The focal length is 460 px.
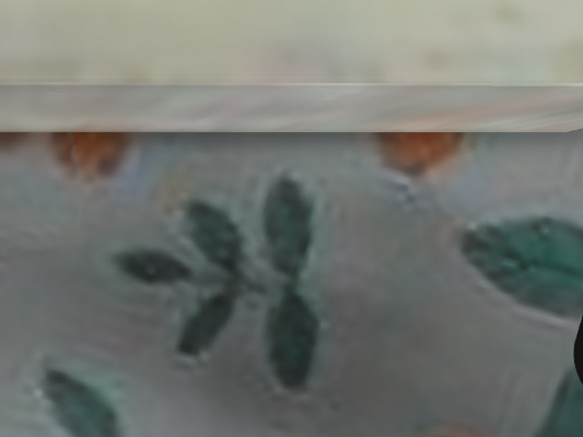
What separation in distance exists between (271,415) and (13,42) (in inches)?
4.26

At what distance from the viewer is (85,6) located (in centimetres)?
7.3

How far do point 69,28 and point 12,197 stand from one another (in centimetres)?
6.9

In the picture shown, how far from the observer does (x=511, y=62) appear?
76 mm

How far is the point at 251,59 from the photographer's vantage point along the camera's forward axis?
7.4 centimetres

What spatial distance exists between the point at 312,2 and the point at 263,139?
5.4cm

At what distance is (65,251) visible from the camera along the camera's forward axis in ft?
0.408

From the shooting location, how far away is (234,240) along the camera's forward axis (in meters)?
0.127

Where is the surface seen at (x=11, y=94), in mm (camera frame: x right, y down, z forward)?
(-49, -22, 80)

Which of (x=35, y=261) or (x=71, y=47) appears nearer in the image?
(x=71, y=47)

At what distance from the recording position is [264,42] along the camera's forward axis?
0.074m

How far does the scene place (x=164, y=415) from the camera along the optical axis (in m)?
0.127

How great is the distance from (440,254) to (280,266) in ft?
0.146

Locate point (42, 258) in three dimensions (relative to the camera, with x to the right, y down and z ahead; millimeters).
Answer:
(-69, 11, 124)

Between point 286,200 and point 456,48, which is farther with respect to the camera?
point 286,200

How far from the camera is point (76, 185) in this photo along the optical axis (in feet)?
0.407

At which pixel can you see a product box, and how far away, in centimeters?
[253,122], 11.0 centimeters
